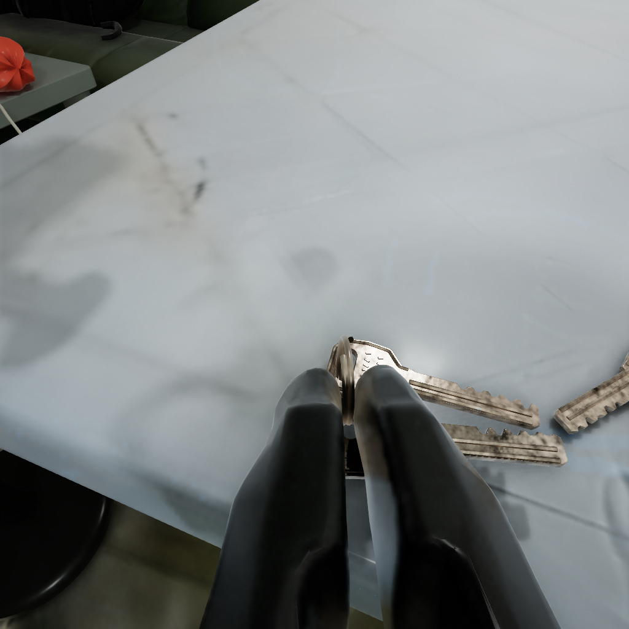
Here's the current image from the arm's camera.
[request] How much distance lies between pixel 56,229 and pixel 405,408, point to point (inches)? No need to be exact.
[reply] 7 in
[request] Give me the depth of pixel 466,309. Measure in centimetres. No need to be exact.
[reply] 16 cm
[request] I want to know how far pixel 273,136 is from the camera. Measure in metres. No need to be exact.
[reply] 0.24 m
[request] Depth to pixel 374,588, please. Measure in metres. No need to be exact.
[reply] 0.10 m
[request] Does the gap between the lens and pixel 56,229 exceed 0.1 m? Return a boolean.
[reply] true
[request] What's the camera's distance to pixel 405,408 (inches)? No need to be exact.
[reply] 3 in
